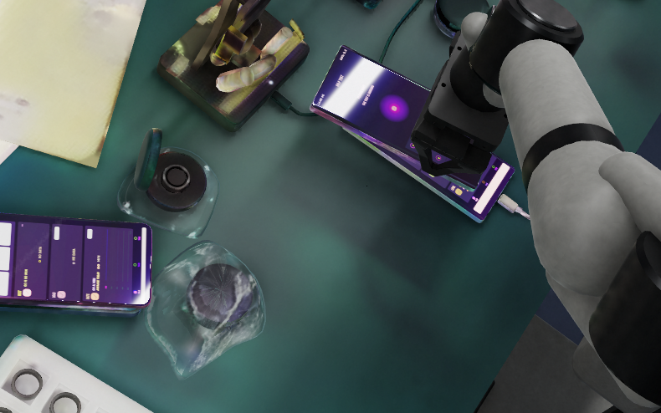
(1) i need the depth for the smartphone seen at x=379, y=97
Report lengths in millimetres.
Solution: The scene depth at the smartphone seen at x=379, y=97 is 1183 mm.
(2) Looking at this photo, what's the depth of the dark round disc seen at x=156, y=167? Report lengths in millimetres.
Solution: The dark round disc seen at x=156, y=167 lies at roughly 1169 mm from the camera.
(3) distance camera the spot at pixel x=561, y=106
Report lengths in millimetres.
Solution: The image puts the spot at pixel x=561, y=106 at a depth of 821 mm.
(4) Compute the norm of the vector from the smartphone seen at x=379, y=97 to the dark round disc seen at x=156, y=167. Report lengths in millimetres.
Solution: The actual distance between the smartphone seen at x=379, y=97 and the dark round disc seen at x=156, y=167 is close to 205 mm.
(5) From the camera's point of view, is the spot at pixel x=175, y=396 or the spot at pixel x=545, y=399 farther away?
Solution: Of the two, the spot at pixel x=545, y=399 and the spot at pixel x=175, y=396, the farther is the spot at pixel x=545, y=399.
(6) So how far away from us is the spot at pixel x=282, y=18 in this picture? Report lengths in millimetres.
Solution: The camera sees the spot at pixel x=282, y=18 at a depth of 1287 mm.
